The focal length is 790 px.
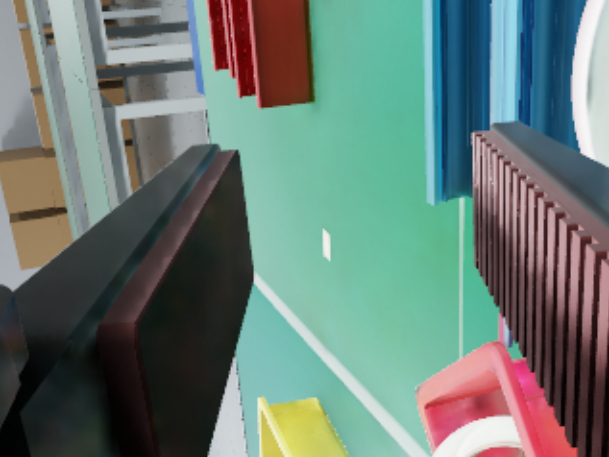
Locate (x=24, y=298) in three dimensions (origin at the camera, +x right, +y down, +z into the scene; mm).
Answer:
(-22, 6, 62)

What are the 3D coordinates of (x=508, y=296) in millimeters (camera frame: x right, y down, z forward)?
(26, 9, 100)

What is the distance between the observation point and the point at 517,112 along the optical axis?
0.286m

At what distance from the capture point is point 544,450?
0.302m

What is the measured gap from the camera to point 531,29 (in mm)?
282

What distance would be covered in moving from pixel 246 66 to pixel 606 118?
0.501 meters

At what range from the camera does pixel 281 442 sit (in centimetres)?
67.2

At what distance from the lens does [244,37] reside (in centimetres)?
63.6

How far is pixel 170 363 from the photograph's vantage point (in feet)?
0.216

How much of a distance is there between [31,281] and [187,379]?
0.016m

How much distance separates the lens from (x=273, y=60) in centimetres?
58.9

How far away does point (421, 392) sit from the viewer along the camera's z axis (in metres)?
0.385
